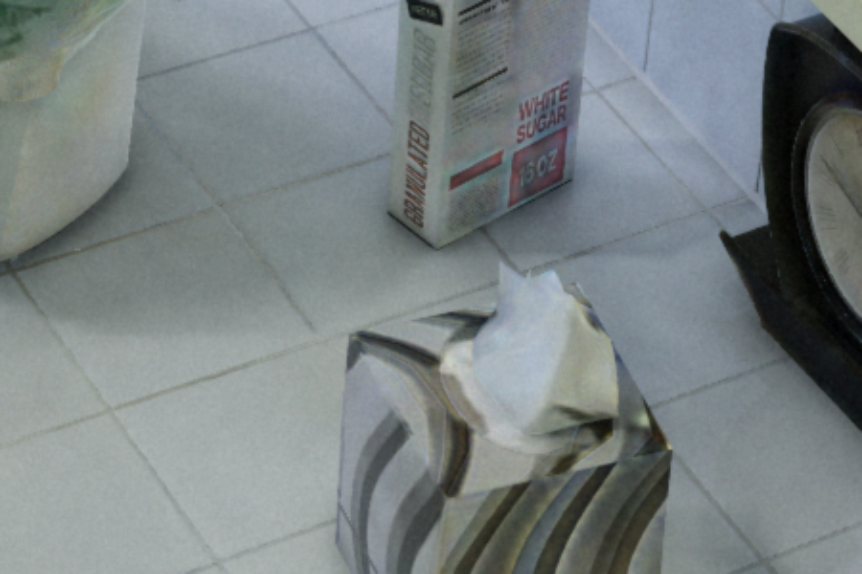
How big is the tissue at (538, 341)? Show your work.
Real size ≈ 6.7 cm
Opposite edges: (523, 277), (559, 430)
Size in the image = √((559 - 523)² + (430 - 277)²) = 157 px
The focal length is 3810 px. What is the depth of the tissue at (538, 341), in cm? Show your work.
Distance from the camera = focal length × real size / size in the image = 3810 × 6.7 / 157 = 162.6 cm
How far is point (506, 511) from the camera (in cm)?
160.9
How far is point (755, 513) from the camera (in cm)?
178.6
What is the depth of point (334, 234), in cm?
191.7
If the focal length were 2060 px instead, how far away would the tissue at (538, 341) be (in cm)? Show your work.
Distance from the camera = focal length × real size / size in the image = 2060 × 6.7 / 157 = 87.9 cm
